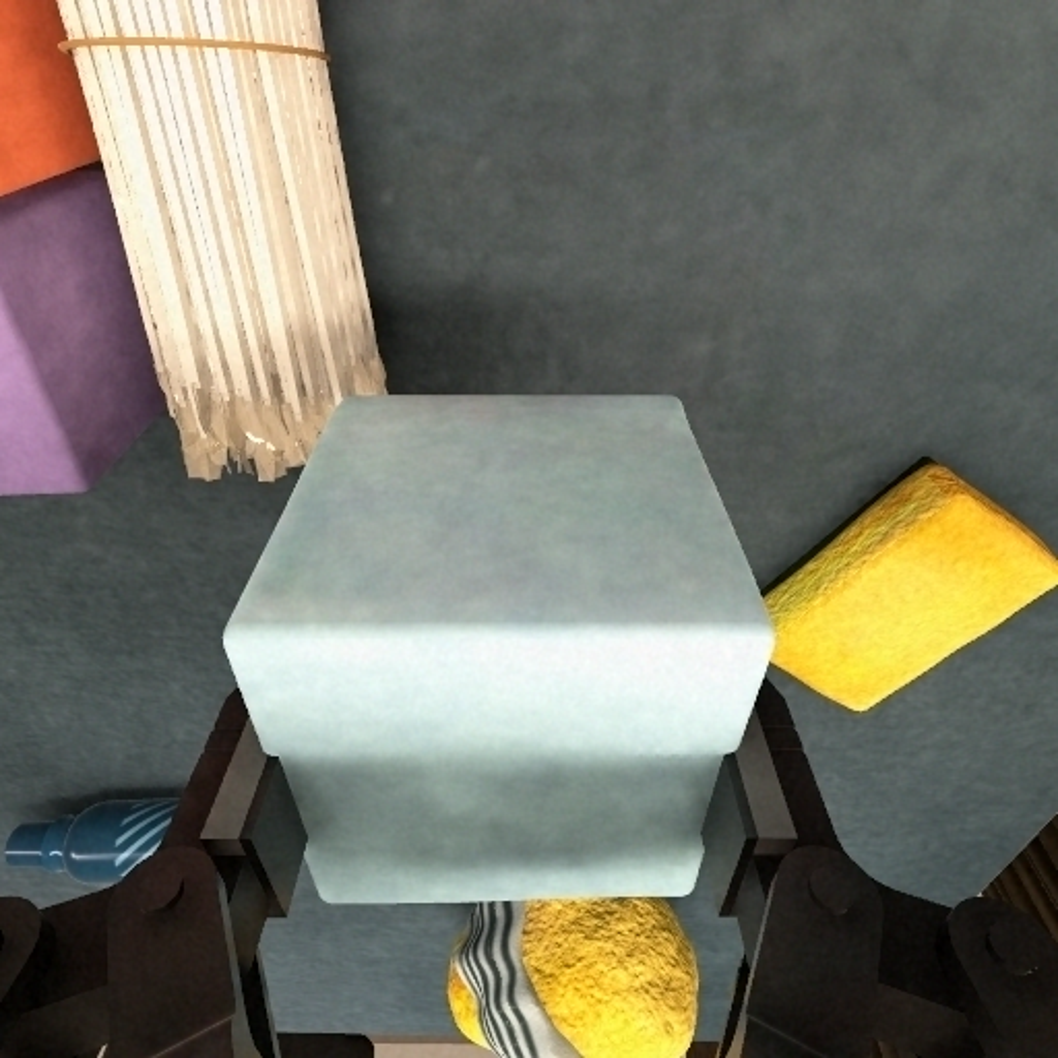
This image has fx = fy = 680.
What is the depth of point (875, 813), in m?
0.410
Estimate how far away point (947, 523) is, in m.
0.241
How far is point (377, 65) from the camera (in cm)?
18.5
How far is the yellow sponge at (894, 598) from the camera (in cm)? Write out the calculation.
Real span ~ 10.1 cm
Endpoints: (798, 678), (1004, 508)
Apparent span = sqrt((1004 - 798)**2 + (678 - 508)**2) = 267 px
Depth = focal length * real span / apparent span = 680 * 10.1 / 267 = 25.7 cm
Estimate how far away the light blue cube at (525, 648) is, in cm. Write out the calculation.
Real span ~ 6.8 cm
Endpoints: (225, 648), (772, 648)
Apparent span = 772 - 225 = 547 px
Depth = focal length * real span / apparent span = 680 * 6.8 / 547 = 8.5 cm
